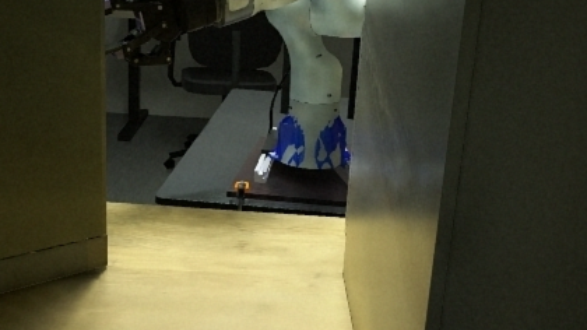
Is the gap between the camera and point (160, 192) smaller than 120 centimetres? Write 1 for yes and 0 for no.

0

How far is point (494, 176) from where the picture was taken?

About 46.5 centimetres.

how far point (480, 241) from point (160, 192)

129.4 centimetres

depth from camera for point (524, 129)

Somewhere near 45.7 centimetres.

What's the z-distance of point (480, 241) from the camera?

About 47.6 centimetres from the camera.

